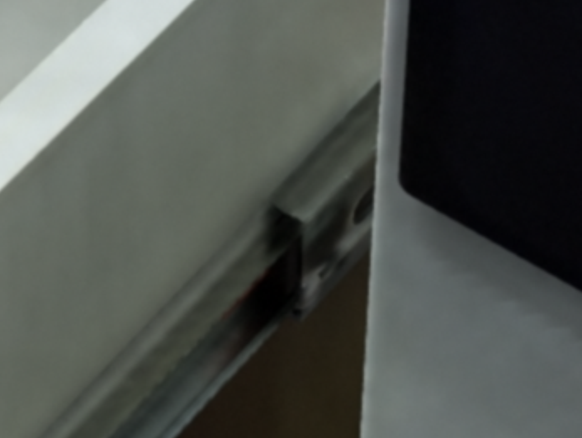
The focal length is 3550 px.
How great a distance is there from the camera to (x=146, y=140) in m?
0.666

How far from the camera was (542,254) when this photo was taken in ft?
1.442

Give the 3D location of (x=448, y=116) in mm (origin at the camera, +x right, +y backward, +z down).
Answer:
(19, -433, -12)

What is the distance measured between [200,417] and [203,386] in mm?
191

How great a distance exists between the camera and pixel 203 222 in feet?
2.320

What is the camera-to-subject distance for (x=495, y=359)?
46.6 cm

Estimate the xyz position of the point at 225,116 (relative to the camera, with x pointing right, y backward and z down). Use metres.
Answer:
(-0.013, -0.691, -0.020)

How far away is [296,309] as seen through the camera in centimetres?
75.0

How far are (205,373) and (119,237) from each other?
6.0cm

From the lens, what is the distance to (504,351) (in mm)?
464

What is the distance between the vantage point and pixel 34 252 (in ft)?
2.128

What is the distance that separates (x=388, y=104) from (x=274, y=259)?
0.901 feet

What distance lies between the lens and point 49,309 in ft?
2.185

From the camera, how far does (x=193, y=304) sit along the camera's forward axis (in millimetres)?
711

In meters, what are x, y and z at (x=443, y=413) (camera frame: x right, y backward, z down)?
(0.021, -0.482, 0.026)

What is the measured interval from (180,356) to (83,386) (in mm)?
21
